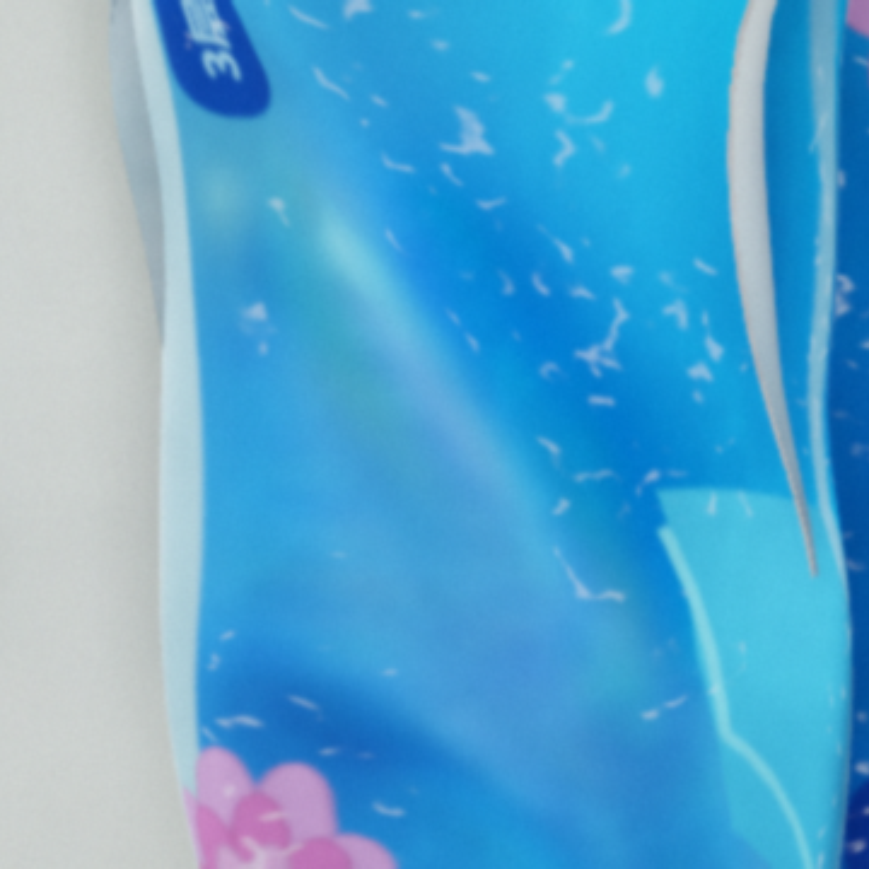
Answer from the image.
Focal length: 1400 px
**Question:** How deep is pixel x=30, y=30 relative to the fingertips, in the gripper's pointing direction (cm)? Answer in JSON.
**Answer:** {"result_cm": 3.4}

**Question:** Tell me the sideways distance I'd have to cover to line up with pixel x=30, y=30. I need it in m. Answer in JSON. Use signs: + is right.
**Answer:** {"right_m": -0.059}

